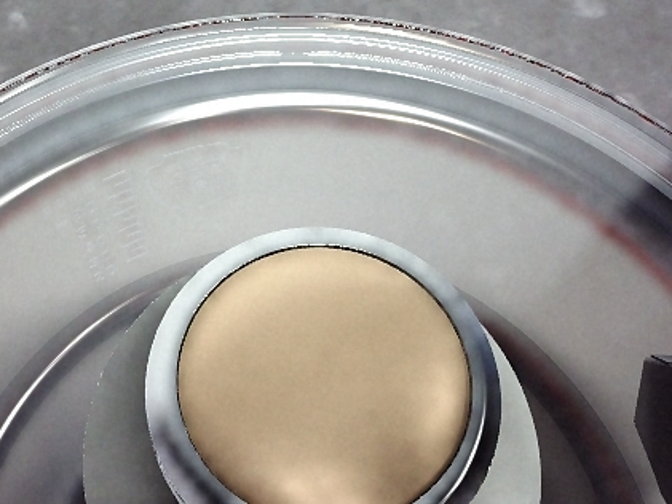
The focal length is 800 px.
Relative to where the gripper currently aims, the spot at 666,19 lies 197 mm to the right and 52 mm up.
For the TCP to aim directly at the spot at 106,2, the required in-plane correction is 86 mm to the left and 61 mm up.
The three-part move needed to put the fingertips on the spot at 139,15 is 68 mm to the left, 55 mm up and 324 mm forward.
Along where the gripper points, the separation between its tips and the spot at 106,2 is 330 mm.
